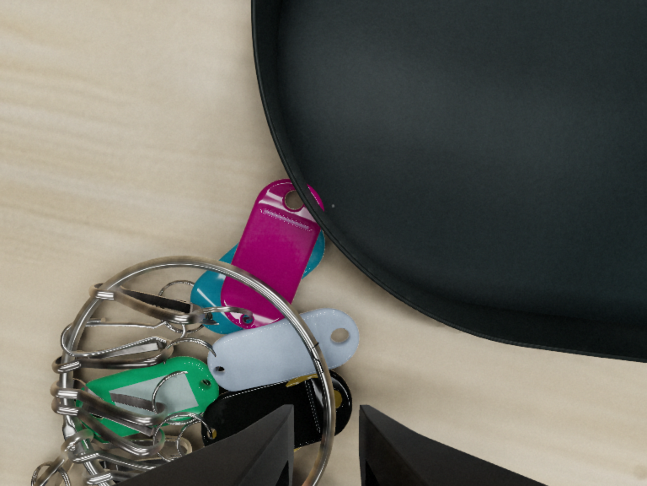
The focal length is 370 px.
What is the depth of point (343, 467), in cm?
12.9
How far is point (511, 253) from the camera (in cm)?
11.6
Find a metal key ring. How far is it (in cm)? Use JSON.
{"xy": [291, 356], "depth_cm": 11.7}
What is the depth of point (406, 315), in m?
0.12
